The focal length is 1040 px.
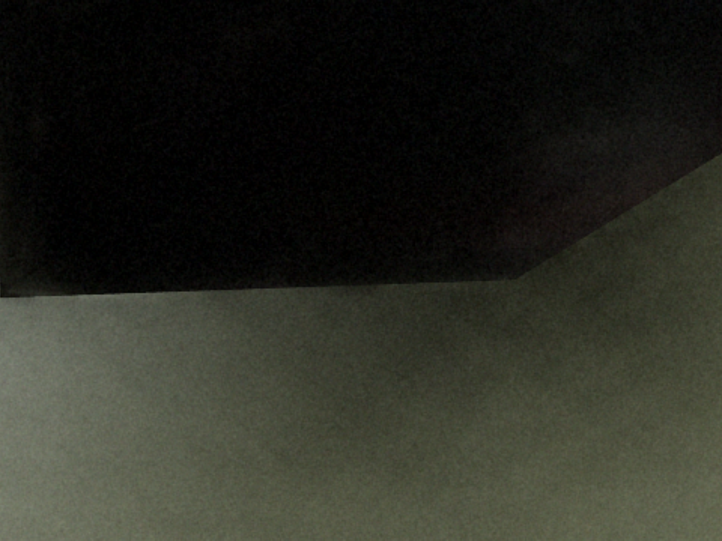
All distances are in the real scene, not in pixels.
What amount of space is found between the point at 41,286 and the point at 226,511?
91mm

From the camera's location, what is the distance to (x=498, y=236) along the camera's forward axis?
115mm

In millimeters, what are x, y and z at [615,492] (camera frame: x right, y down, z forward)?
(50, 44, 206)

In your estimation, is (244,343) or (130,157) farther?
(244,343)

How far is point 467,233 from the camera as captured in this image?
11.3 cm

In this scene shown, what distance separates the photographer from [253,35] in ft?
0.272

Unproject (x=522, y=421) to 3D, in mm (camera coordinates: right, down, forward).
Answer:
(31, 29, 201)

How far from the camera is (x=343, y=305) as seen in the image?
0.193 meters

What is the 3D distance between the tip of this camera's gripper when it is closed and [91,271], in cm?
2.7

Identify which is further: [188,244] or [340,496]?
[340,496]

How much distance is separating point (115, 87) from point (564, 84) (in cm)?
4.2

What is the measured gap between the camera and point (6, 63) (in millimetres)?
111

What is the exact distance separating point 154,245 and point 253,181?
0.017 m

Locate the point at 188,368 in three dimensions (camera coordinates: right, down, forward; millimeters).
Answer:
(-32, 18, 191)

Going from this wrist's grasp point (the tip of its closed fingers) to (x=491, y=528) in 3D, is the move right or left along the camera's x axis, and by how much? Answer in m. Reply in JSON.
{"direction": "right", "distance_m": 0.035}

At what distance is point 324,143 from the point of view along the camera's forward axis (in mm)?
93

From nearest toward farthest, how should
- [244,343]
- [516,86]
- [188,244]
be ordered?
[516,86] < [188,244] < [244,343]

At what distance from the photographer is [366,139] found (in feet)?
0.304

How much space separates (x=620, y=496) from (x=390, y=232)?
0.117m

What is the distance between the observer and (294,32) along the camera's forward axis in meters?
0.080

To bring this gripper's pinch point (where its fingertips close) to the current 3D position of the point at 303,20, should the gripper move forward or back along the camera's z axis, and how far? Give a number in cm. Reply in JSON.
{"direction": "back", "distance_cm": 2.5}

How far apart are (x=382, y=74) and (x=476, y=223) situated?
3.1 centimetres

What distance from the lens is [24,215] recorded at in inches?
4.43

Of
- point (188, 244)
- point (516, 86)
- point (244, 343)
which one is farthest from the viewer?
point (244, 343)

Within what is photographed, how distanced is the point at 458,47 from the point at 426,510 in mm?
136

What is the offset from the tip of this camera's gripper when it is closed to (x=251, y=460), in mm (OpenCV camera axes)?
(-11, 22, 91)

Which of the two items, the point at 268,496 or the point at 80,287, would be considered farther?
the point at 268,496
